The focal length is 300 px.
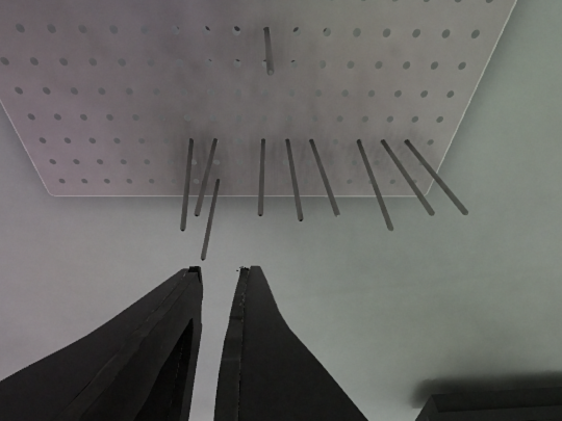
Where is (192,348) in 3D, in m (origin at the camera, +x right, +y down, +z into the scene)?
(-0.022, 0.034, 0.074)

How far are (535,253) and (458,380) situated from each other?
19.8cm

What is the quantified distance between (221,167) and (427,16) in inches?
3.55

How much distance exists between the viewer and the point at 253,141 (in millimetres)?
124

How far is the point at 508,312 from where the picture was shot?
9.49 inches

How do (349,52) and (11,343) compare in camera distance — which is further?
(11,343)

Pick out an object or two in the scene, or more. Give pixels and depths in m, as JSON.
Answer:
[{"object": "steel pin", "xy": [206, 245], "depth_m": 0.103}]

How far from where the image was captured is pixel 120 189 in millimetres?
135

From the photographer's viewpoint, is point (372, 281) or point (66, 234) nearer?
point (66, 234)

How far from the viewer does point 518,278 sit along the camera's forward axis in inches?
8.41

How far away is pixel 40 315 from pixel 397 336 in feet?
0.92

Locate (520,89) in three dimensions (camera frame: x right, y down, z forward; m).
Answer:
(0.098, -0.050, 0.131)

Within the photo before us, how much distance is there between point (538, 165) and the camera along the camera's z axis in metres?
0.16

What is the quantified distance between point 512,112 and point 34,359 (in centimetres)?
38.2

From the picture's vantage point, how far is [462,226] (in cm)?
17.9

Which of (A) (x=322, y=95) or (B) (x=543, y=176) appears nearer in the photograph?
(A) (x=322, y=95)

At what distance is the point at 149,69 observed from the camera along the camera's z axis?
105 millimetres

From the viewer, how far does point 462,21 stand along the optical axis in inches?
4.04
